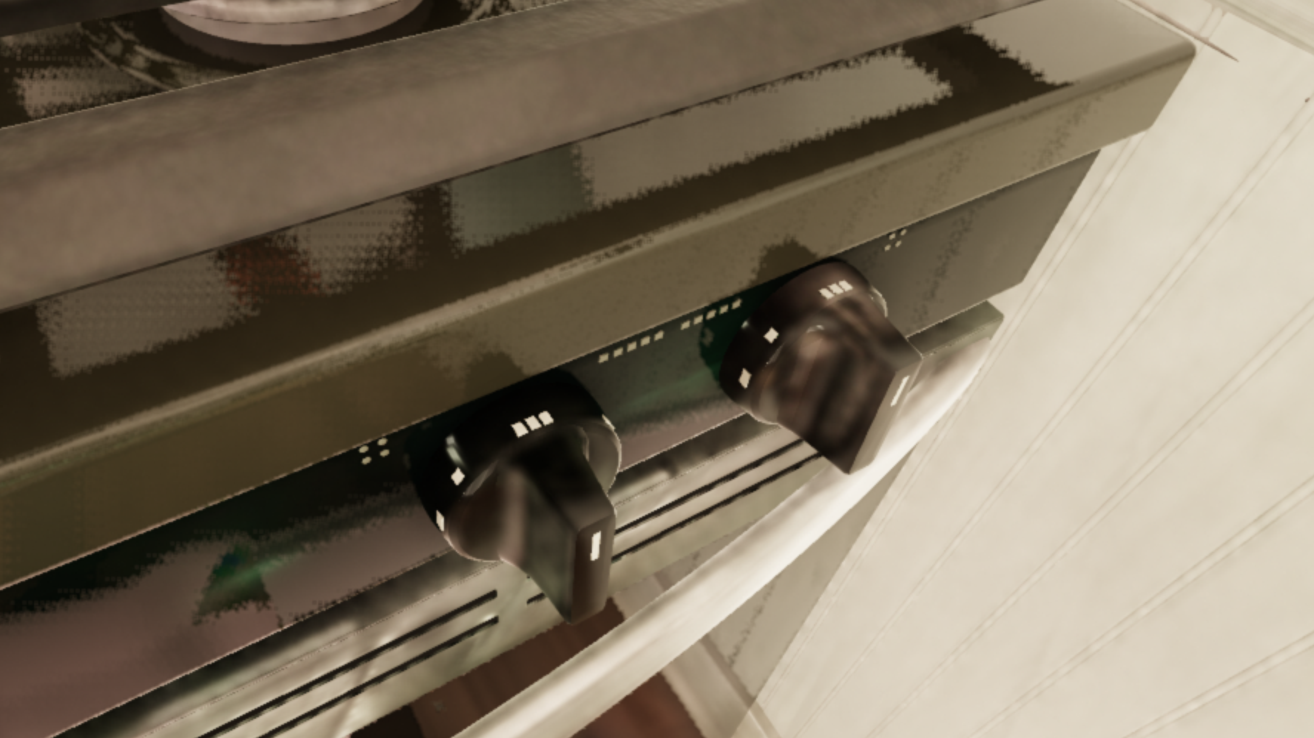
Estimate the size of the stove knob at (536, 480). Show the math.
True size ≈ 4.5 cm
Edge pixels: (455, 428), (615, 531)
Apparent size = √((615 − 455)² + (531 − 428)²) = 190 px
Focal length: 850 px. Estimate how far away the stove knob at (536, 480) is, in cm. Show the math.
Distance = focal length × true size ÷ apparent size = 850 × 4.5 ÷ 190 = 20.1 cm
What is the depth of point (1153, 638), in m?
0.414
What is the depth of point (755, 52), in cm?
16.6
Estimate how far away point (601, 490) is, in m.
0.189
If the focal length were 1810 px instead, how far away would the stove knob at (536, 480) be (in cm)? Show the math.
Distance = focal length × true size ÷ apparent size = 1810 × 4.5 ÷ 190 = 42.9 cm
